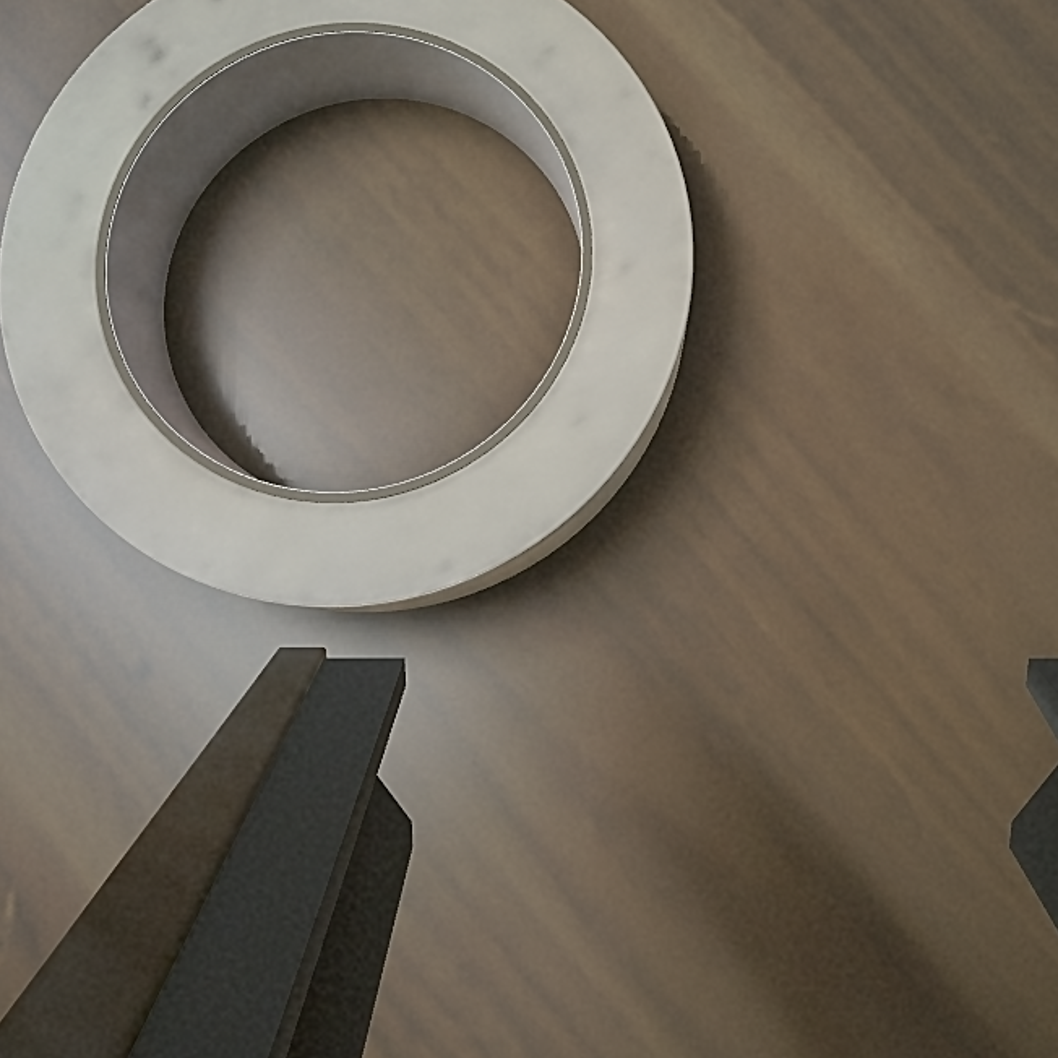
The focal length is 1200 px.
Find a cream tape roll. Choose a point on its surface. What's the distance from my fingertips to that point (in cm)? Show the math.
Where the fingertips would meet: at (708, 728), depth ≈ 11.9 cm
Cream tape roll: at (524, 492), depth ≈ 18.8 cm
Forward = object depth - fingertip depth = 18.8 - 11.9 = 6.9 cm
Right of the fingertips ≈ -2.2 cm
Down from the fingertips ≈ -2.1 cm
Distance = √(forward² + right² + down²) = √(6.9² + (-2.2)² + (-2.1)²) = 7.5 cm
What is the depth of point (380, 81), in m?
0.219
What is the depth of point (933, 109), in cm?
22.2
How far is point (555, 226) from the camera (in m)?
0.221
